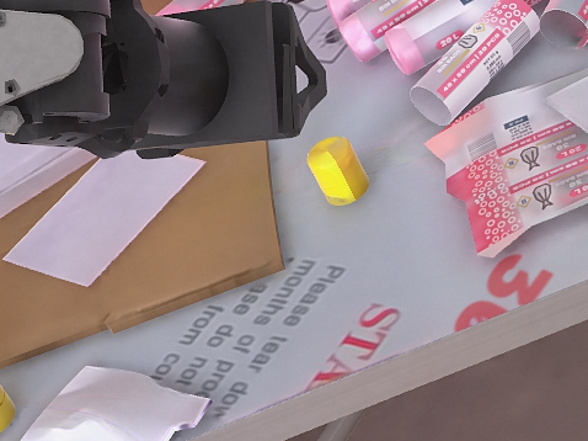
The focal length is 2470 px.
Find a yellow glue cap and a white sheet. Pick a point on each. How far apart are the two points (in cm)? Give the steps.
Yellow glue cap: at (336, 180), depth ≈ 134.9 cm
White sheet: at (63, 244), depth ≈ 143.4 cm
Gap in the image plane ≈ 15.7 cm
Depth gap = 143.4 − 134.9 = 8.5 cm
Distance = √(gap in the image plane² + depth gap²) = √(15.7² + 8.5²) = 17.9 cm
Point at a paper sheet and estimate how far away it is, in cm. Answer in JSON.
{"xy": [79, 158], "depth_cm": 149.5}
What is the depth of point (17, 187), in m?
1.500
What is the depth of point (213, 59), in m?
1.199
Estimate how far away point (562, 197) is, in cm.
126.4
